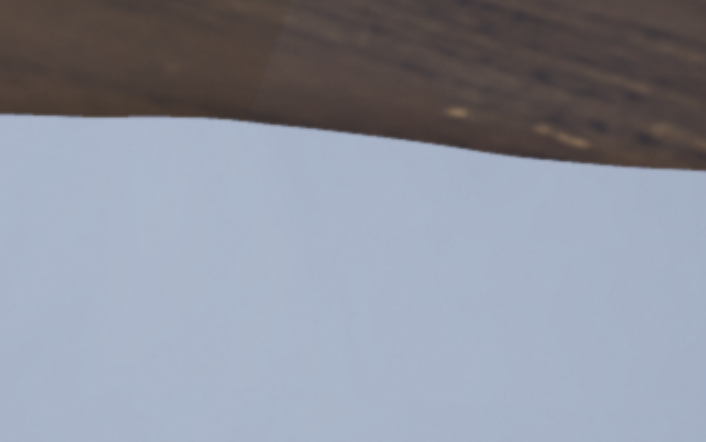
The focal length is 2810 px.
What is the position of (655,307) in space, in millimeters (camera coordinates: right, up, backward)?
(39, -11, -364)

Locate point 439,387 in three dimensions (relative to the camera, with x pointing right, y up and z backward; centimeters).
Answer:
(1.1, -2.1, -35.7)

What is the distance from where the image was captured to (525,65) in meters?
0.383

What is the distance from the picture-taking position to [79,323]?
35.7 cm

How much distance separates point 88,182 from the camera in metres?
0.365

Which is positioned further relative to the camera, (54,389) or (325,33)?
(325,33)

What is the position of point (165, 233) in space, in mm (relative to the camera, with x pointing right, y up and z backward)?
(-24, -2, -363)

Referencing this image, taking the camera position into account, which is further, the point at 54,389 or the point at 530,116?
the point at 530,116

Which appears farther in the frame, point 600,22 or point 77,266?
point 600,22

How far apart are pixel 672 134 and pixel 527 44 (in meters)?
0.024

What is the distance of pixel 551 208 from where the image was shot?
1.214ft

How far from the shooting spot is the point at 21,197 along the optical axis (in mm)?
364

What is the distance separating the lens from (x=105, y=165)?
1.201 ft

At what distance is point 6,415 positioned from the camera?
352mm

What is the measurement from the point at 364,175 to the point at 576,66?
0.036 meters

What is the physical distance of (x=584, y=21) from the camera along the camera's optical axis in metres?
0.387

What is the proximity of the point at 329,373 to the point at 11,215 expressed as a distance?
0.152 feet

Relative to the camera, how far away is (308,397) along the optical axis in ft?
1.165

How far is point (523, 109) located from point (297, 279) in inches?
1.65

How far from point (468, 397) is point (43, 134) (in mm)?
66

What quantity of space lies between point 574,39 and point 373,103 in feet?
0.098
